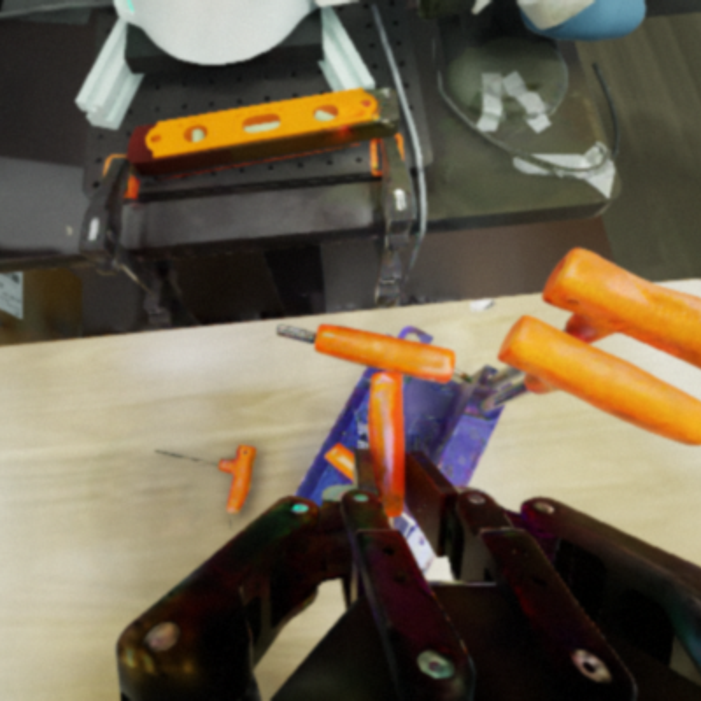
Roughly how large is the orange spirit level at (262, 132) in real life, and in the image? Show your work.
True size ≈ 22.7 cm
Edge pixels: (126, 155), (399, 110)
Apparent size = √((399 − 126)² + (155 − 110)²) = 277 px
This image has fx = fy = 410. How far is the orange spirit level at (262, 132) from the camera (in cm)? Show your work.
Distance = focal length × true size ÷ apparent size = 410 × 22.7 ÷ 277 = 33.6 cm
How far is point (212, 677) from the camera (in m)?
0.07
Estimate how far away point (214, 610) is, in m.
0.08
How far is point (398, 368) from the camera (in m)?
0.21
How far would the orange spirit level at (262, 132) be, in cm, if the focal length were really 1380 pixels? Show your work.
Distance = focal length × true size ÷ apparent size = 1380 × 22.7 ÷ 277 = 113.1 cm
